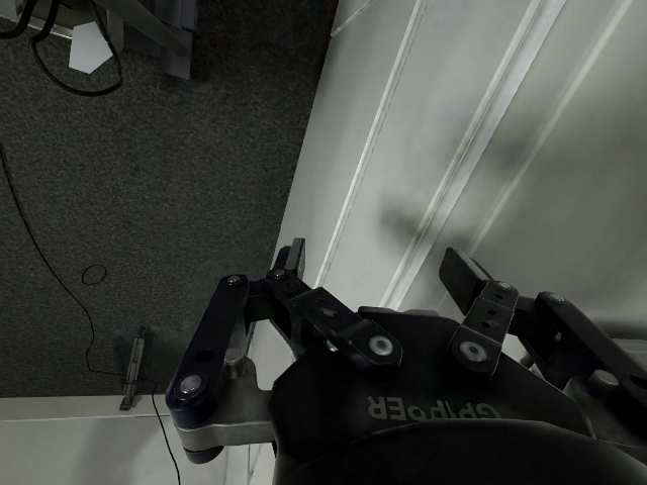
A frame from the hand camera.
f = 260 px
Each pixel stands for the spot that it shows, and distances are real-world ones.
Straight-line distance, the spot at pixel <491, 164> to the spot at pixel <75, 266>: 137.9 centimeters.
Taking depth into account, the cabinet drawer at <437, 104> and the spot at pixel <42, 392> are 200.0 centimeters apart.
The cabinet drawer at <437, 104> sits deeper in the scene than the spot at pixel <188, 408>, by 18.4 centimeters.
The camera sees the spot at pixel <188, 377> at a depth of 6.7 centimeters.
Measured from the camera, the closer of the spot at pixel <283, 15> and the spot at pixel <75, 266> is the spot at pixel <283, 15>.
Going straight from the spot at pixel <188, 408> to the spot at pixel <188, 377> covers 0.8 centimeters.
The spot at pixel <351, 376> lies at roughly 7.2 centimeters from the camera.
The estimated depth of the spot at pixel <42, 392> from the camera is 126.6 centimeters.
